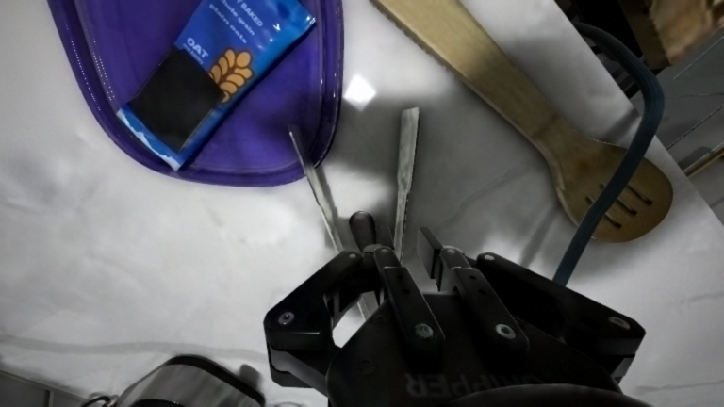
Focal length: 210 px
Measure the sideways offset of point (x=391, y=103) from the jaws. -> left: 11 millimetres
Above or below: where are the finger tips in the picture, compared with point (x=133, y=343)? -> above
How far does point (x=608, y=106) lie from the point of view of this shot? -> 149 millimetres
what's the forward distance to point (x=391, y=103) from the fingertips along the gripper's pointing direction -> 11 millimetres
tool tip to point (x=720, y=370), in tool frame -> right: 401 millimetres; down: 193 millimetres; forward: 36 millimetres
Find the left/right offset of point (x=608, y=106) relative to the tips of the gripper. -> right: 141 millimetres
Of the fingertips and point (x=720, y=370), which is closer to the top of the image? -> the fingertips
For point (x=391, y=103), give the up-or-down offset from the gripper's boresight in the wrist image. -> up: 98 millimetres
